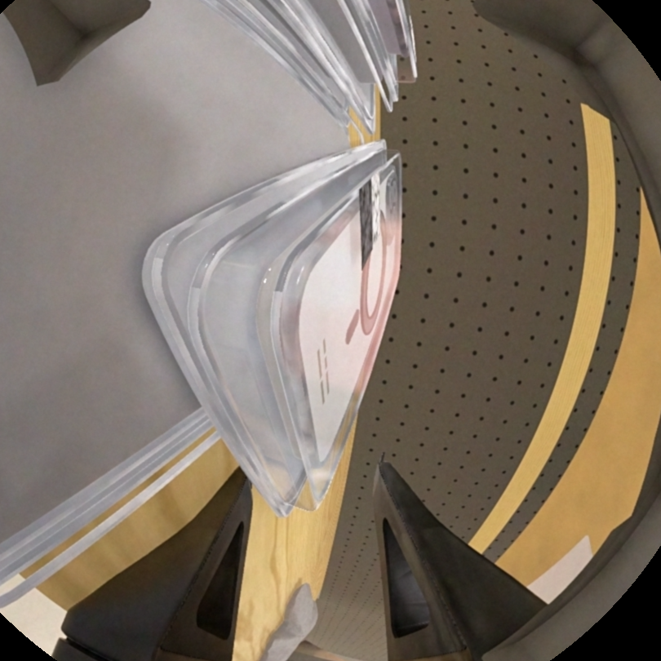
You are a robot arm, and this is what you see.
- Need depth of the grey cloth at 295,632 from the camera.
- About 189 mm
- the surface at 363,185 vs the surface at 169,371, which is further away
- The surface at 363,185
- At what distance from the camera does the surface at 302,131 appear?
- About 66 mm
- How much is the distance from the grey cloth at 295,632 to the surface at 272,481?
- About 296 mm
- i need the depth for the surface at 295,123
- About 62 mm
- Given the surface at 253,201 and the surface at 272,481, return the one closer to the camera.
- The surface at 253,201
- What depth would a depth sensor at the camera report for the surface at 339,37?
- About 61 mm
